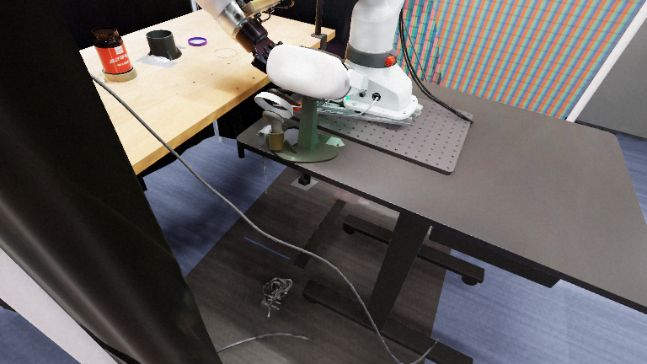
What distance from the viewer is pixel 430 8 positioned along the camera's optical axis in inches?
55.05

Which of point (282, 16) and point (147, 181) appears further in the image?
point (147, 181)

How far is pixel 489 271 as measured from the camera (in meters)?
1.570

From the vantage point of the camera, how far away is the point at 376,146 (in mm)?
797

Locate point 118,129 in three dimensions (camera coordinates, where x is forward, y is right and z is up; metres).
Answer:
(0.765, -0.482, 0.124)

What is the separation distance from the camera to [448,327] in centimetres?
135.5

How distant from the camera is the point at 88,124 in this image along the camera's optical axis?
31.2cm

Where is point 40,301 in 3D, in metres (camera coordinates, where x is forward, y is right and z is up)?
(0.380, -0.331, -0.139)

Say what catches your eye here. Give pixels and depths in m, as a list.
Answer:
- beige tape roll [114, 79]: 0.916 m
- vr hand controller [272, 116]: 0.732 m
- white vr headset [284, 60]: 0.656 m
- jelly jar [108, 56]: 0.873 m

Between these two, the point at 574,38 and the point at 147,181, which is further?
the point at 147,181

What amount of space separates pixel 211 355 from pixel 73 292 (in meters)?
0.311

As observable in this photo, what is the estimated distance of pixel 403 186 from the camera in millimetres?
713

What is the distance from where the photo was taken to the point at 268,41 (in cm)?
86.4

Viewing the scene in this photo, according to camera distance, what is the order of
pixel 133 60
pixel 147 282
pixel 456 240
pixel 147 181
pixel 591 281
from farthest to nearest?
pixel 147 181
pixel 133 60
pixel 456 240
pixel 591 281
pixel 147 282

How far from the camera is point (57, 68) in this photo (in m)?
0.276

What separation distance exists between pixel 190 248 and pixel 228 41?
0.943m

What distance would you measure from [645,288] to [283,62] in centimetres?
77.5

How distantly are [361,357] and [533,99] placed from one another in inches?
51.94
